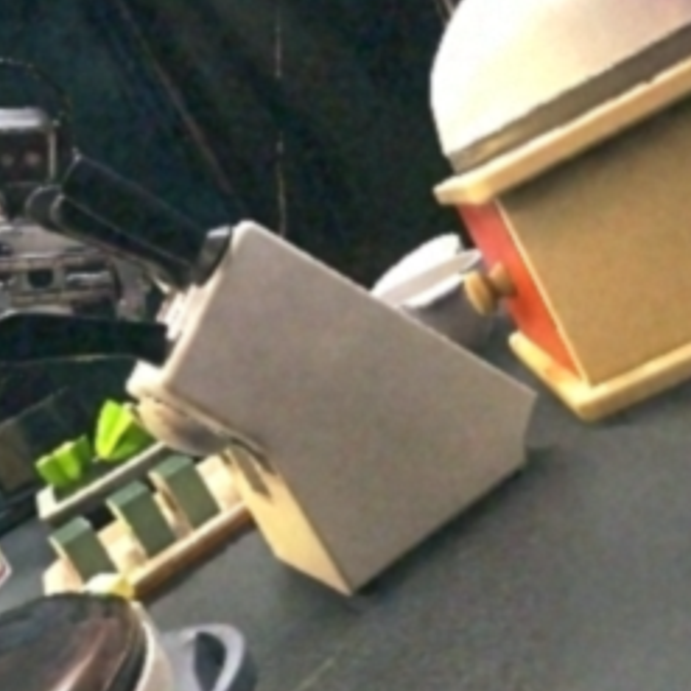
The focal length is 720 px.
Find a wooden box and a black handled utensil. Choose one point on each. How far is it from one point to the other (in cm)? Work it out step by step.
Wooden box: at (670, 261), depth ≈ 27.9 cm
Black handled utensil: at (146, 219), depth ≈ 23.3 cm
Difference in the image plane ≈ 19.4 cm
Depth difference = 27.9 - 23.3 = 4.6 cm
Straight-line distance = sqrt(difference in the image plane^2 + depth difference^2) = sqrt(19.4^2 + 4.6^2) = 19.9 cm
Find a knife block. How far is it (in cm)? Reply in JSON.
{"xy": [373, 490], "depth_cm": 25.3}
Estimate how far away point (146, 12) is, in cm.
104.0
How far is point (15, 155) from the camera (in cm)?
48.9
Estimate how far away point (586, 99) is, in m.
0.281
